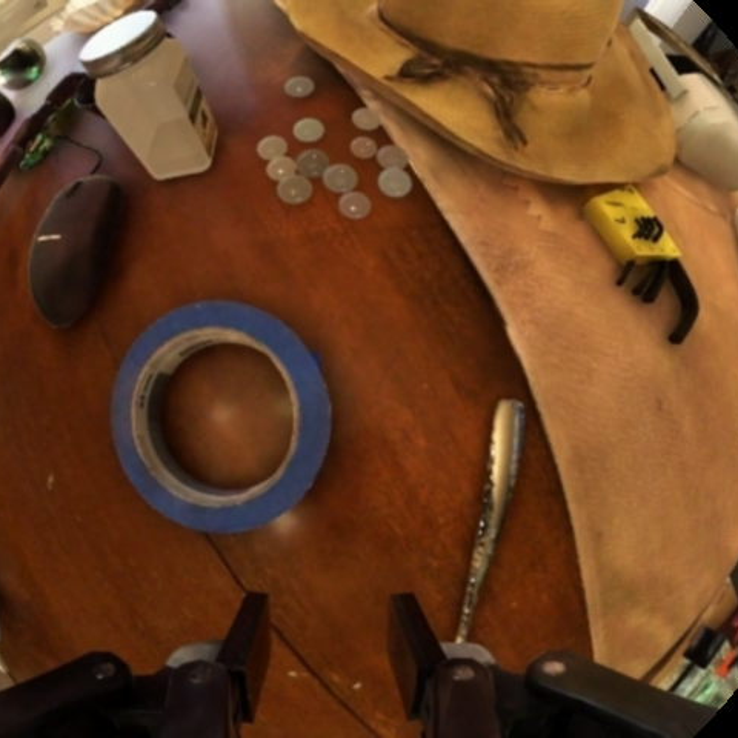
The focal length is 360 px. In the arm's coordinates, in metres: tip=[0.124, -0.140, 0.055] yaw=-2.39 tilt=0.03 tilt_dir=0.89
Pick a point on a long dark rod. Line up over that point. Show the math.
Long dark rod: at (62, 88)
Going straight down, the gripper lands at: (333, 537)
Error right in the image ≈ -0.244 m
Error up in the image ≈ 0.341 m
Image right, in the arm's axes = (cos(yaw), sin(yaw)) = (cos(-2.39), sin(-2.39)) = (-0.731, -0.683)
Image up, in the arm's axes = (-sin(yaw), cos(yaw)) = (0.683, -0.731)
Move = error right · image right + error up · image up = -0.244 · (-0.731, -0.683) + 0.341 · (0.683, -0.731) = (0.411, -0.083) m
Target = tip + move = (0.124, -0.140) + (0.411, -0.083) = (0.535, -0.223) m
Length of the move = √(0.411² + (-0.083)²) = 0.419 m
Lined up before moving (within 0.02 m)? 0.419 ≥ 0.02, so no
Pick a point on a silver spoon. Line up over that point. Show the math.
Silver spoon: at (495, 489)
Going straight down, the gripper lands at: (333, 537)
Error right in the image ≈ 0.083 m
Error up in the image ≈ 0.023 m
Image right, in the arm's axes = (cos(yaw), sin(yaw)) = (cos(-2.39), sin(-2.39)) = (-0.731, -0.683)
Image up, in the arm's axes = (-sin(yaw), cos(yaw)) = (0.683, -0.731)
Move = error right · image right + error up · image up = 0.083 · (-0.731, -0.683) + 0.023 · (0.683, -0.731) = (-0.045, -0.074) m
Target = tip + move = (0.124, -0.140) + (-0.045, -0.074) = (0.079, -0.214) m
Length of the move = √((-0.045)² + (-0.074)²) = 0.087 m
Lined up before moving (within 0.02 m)? 0.087 ≥ 0.02, so no
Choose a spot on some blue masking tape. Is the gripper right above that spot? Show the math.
Blue masking tape: at (169, 340)
Going straight down, the gripper lands at: (333, 537)
Error right in the image ≈ -0.076 m
Error up in the image ≈ 0.097 m
Image right, in the arm's axes = (cos(yaw), sin(yaw)) = (cos(-2.39), sin(-2.39)) = (-0.731, -0.683)
Image up, in the arm's axes = (-sin(yaw), cos(yaw)) = (0.683, -0.731)
Move = error right · image right + error up · image up = -0.076 · (-0.731, -0.683) + 0.097 · (0.683, -0.731) = (0.122, -0.019) m
Target = tip + move = (0.124, -0.140) + (0.122, -0.019) = (0.246, -0.159) m
Length of the move = √(0.122² + (-0.019)²) = 0.123 m
Lined up (within 0.02 m)? 0.123 ≥ 0.02, so no
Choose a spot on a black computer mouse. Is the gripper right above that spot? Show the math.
Black computer mouse: at (66, 288)
Going straight down, the gripper lands at: (333, 537)
Error right in the image ≈ -0.155 m
Error up in the image ≈ 0.133 m
Image right, in the arm's axes = (cos(yaw), sin(yaw)) = (cos(-2.39), sin(-2.39)) = (-0.731, -0.683)
Image up, in the arm's axes = (-sin(yaw), cos(yaw)) = (0.683, -0.731)
Move = error right · image right + error up · image up = -0.155 · (-0.731, -0.683) + 0.133 · (0.683, -0.731) = (0.204, 0.009) m
Target = tip + move = (0.124, -0.140) + (0.204, 0.009) = (0.328, -0.131) m
Length of the move = √(0.204² + 0.009²) = 0.204 m
Lined up (within 0.02 m)? 0.204 ≥ 0.02, so no
